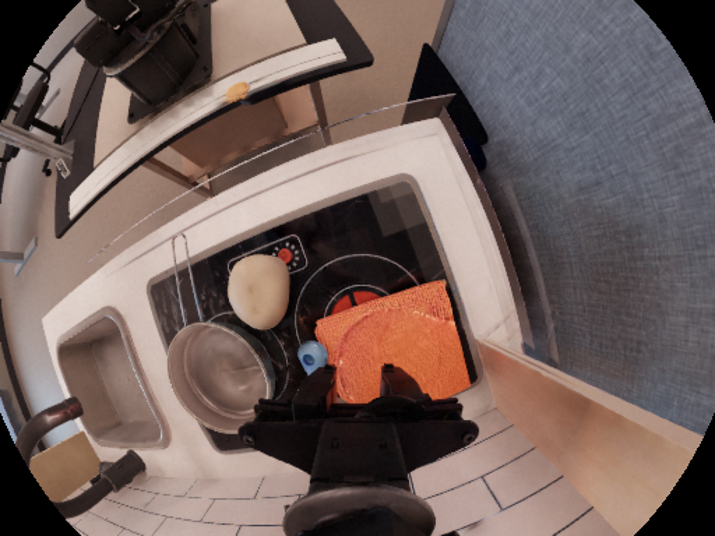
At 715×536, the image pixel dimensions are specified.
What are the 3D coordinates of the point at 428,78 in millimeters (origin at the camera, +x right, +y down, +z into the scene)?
(104, -279, 313)

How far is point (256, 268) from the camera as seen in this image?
171 mm

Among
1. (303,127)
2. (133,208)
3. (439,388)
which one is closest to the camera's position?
(439,388)

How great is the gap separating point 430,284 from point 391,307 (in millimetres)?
35

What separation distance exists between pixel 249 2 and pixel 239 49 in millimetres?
123

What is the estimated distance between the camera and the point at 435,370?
19.8cm

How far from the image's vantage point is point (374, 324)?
7.80 inches

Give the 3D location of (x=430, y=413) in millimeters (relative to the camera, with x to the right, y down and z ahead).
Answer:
(34, 67, 106)

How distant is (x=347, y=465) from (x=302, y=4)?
44.9 cm

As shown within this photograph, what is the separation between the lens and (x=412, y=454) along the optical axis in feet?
0.290

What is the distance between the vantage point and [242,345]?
8.03 inches

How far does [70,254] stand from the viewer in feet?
2.826

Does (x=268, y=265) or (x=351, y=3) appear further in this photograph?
(x=351, y=3)

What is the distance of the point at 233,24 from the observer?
21.5 centimetres

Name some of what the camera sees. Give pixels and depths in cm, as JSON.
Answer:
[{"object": "silver metal pan", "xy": [222, 370], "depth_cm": 20.4}, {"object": "beige potato", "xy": [268, 292], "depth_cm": 17.3}]

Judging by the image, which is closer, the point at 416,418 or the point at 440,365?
the point at 416,418

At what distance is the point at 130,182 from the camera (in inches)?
34.11

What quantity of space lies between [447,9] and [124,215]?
1.341m
